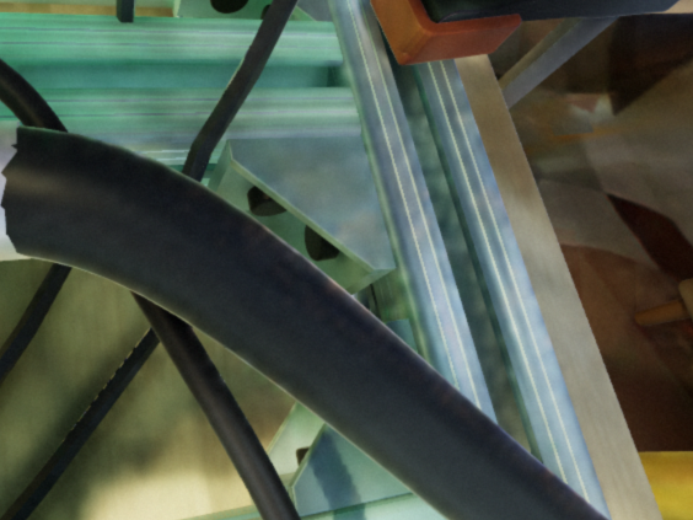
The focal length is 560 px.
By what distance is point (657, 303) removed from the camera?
1.48 m

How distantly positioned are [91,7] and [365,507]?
6.78 inches

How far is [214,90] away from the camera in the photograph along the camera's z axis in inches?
5.45

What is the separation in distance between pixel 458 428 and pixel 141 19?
4.80 inches

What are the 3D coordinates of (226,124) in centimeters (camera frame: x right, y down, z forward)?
(-2.7, -2.9, 11.7)

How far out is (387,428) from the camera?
8.0 centimetres

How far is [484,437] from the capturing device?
3.47 inches

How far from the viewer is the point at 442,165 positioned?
164mm

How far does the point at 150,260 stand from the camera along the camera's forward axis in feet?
0.20

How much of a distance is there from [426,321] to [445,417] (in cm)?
5.9

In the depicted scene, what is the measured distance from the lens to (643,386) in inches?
54.20

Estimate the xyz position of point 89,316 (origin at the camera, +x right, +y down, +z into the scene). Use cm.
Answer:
(-7.2, 1.6, 14.2)

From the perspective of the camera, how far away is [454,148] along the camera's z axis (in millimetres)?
165

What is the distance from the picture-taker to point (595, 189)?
1.53 meters

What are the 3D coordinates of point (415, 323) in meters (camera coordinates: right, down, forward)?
(0.014, 0.015, 0.141)
